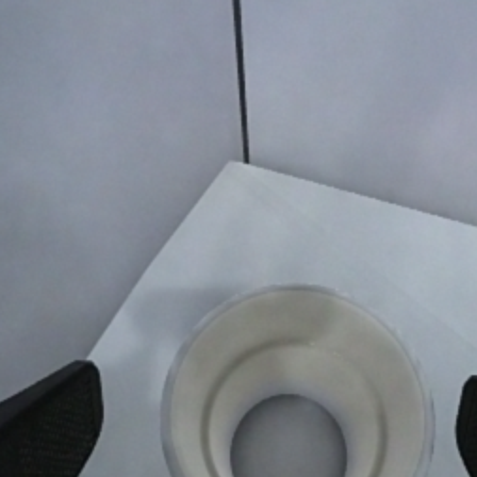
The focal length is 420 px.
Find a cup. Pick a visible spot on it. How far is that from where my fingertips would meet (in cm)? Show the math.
Where the fingertips would meet: at (281, 398), depth ≈ 11.7 cm
Cup: at (328, 415), depth ≈ 18.1 cm
Ahead = object depth − fingertip depth = 18.1 − 11.7 = 6.4 cm
Right of the fingertips ≈ 2.0 cm
Down from the fingertips ≈ 2.8 cm
Total distance = √(ahead² + right² + down²) = √(6.4² + 2.0² + 2.8²) = 7.3 cm
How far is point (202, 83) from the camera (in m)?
0.225
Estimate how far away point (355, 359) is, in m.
0.144
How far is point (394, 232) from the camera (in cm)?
25.8
